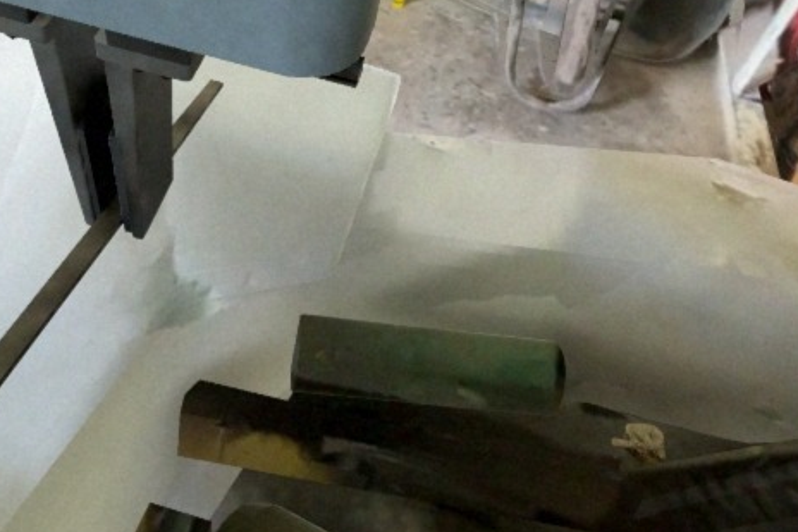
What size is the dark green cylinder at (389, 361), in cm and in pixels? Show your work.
Actual size ≈ 12.6 cm
Edge pixels: (294, 352), (565, 378)
Apparent size = √((565 − 294)² + (378 − 352)²) = 272 px
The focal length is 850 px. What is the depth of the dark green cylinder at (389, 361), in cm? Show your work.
Depth = focal length × actual size / apparent size = 850 × 12.6 / 272 = 39.4 cm
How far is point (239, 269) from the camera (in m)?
0.34
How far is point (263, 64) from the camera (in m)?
0.21
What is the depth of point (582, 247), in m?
0.41
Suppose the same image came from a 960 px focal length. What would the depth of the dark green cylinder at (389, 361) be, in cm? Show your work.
Depth = focal length × actual size / apparent size = 960 × 12.6 / 272 = 44.5 cm
